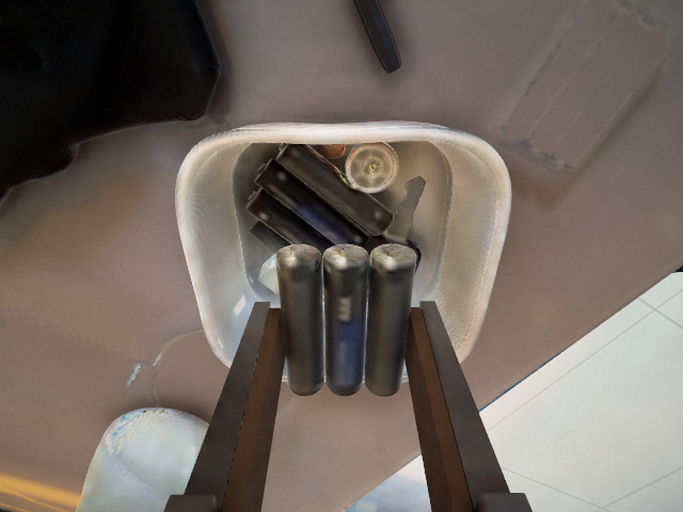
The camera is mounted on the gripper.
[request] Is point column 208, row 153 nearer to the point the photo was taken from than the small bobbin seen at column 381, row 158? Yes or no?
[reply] Yes.
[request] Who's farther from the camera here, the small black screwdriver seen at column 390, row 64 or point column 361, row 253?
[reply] The small black screwdriver seen at column 390, row 64.
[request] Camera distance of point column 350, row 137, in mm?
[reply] Around 90mm.
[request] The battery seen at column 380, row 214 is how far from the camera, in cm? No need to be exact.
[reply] Around 13cm.
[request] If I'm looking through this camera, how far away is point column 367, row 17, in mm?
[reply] Around 109mm.
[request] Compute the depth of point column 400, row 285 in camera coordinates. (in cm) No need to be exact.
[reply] Around 9cm.
